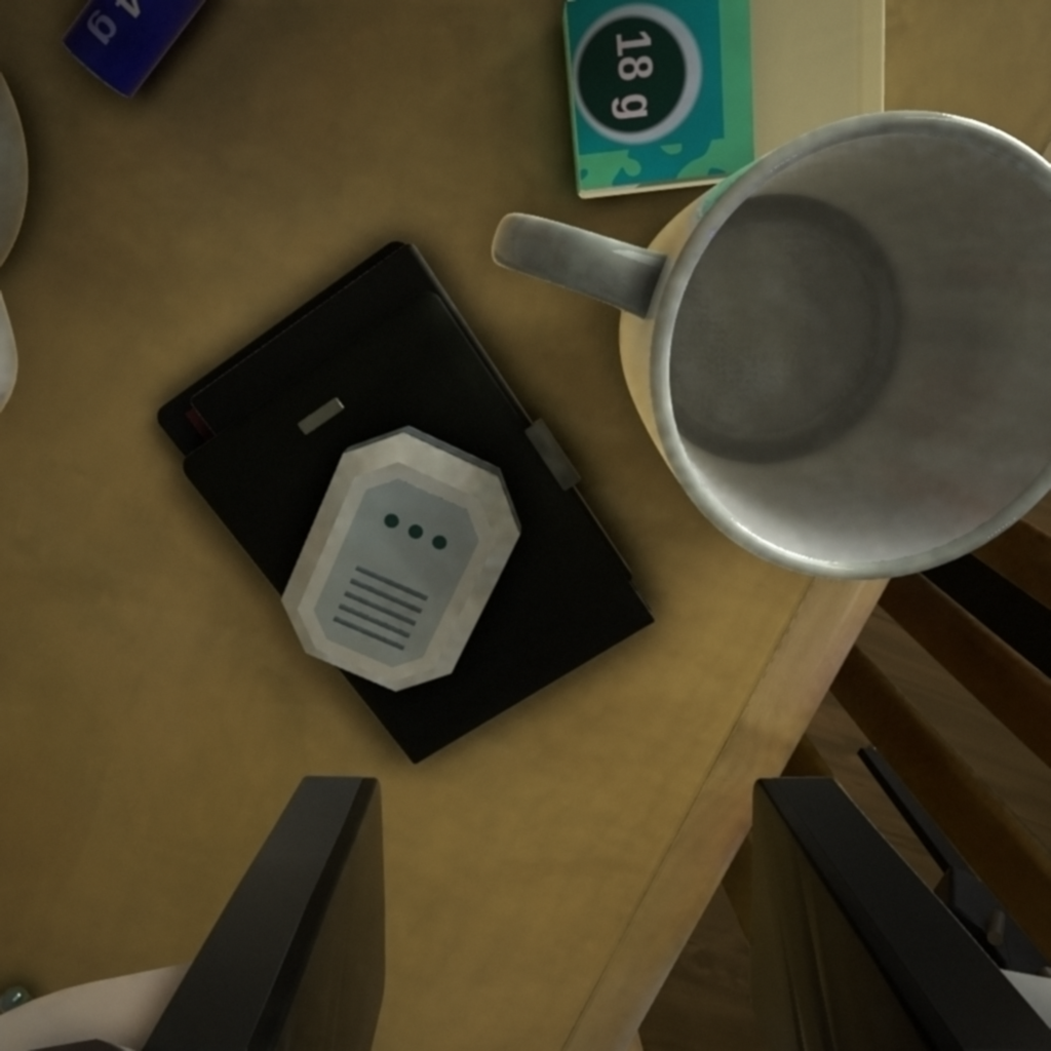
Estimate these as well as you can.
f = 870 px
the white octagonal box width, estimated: 45 millimetres
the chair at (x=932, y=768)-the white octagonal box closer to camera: the white octagonal box
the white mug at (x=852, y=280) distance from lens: 213 millimetres
